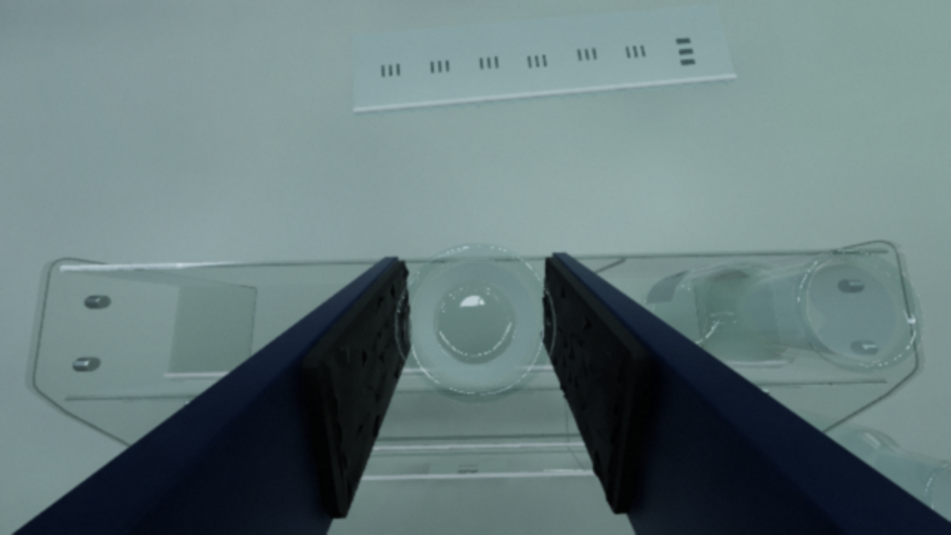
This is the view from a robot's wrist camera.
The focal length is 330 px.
From the lens, the clear reagent bottle near [500, 344] is about 15cm away.
To grasp the clear reagent bottle near [500, 344], the gripper must open about 3cm.
